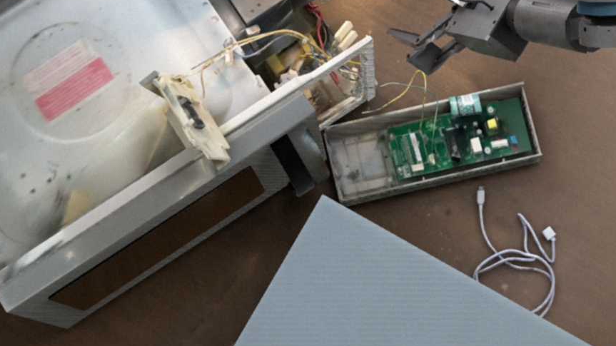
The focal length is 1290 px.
| the surface at [241, 149] depth | 4.7 feet |
| the surface at [240, 304] depth | 5.5 feet |
| the white cable @ [549, 236] depth | 5.5 feet |
| the cream plastic plate @ [180, 94] depth | 4.6 feet |
| the control panel @ [359, 167] depth | 5.6 feet |
| the surface at [135, 42] depth | 4.8 feet |
| relative depth the surface at [378, 71] wrt the surface at [417, 336] | 1.8 feet |
| the surface at [195, 206] minus the surface at [357, 283] depth | 0.9 feet |
